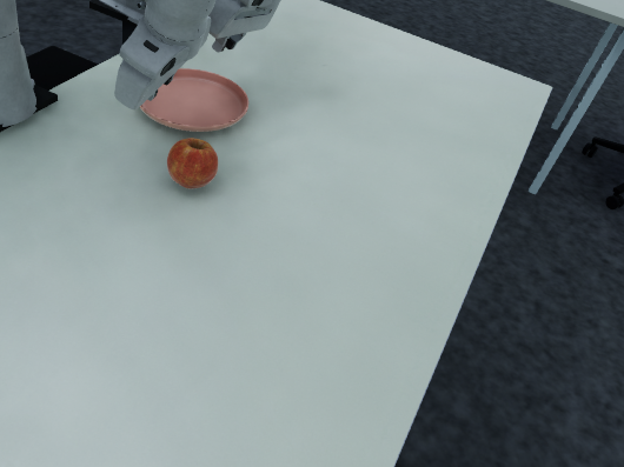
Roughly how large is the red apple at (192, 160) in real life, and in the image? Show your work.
Actual span ≈ 7.8 cm
Edge pixels: (192, 137), (192, 189)
Apparent span = 189 - 137 = 52 px
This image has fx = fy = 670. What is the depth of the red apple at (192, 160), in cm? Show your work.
Depth = focal length · actual span / apparent span = 670 · 7.8 / 52 = 100.5 cm
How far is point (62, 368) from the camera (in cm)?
75.1
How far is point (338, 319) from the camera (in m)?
0.890
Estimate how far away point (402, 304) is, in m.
0.936
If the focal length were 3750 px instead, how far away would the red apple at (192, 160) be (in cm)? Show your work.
Depth = focal length · actual span / apparent span = 3750 · 7.8 / 52 = 562.5 cm
